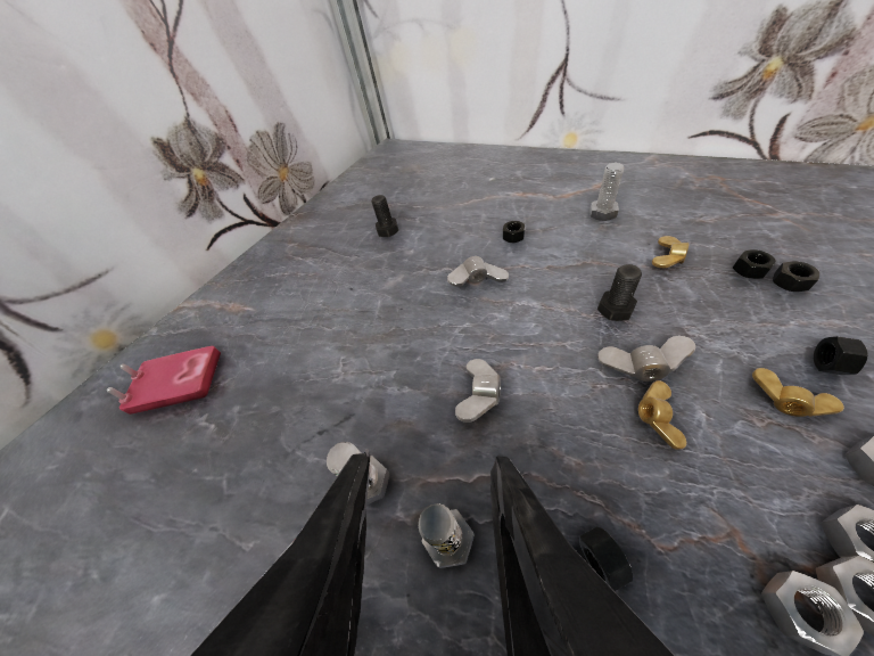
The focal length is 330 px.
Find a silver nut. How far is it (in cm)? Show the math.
Position in the image: (843, 639)
Edges: (798, 642), (826, 584)
Span in the image = √((826 − 798)² + (642 − 584)²) = 64 px
Actual span ≈ 2.6 cm
Depth = focal length × actual span ÷ span in the image = 330 × 2.6 ÷ 64 = 13.4 cm
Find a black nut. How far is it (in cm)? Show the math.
Position in the image: (830, 351)
Edges: (837, 374), (843, 337)
Span in the image = √((843 − 837)² + (374 − 337)²) = 37 px
Actual span ≈ 2.2 cm
Depth = focal length × actual span ÷ span in the image = 330 × 2.2 ÷ 37 = 19.6 cm
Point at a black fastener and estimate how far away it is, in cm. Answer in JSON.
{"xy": [753, 267], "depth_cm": 25.3}
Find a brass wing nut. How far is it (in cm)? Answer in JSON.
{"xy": [789, 402], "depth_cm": 19.5}
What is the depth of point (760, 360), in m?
0.217
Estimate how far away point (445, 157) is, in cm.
47.9
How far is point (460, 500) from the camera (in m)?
0.193
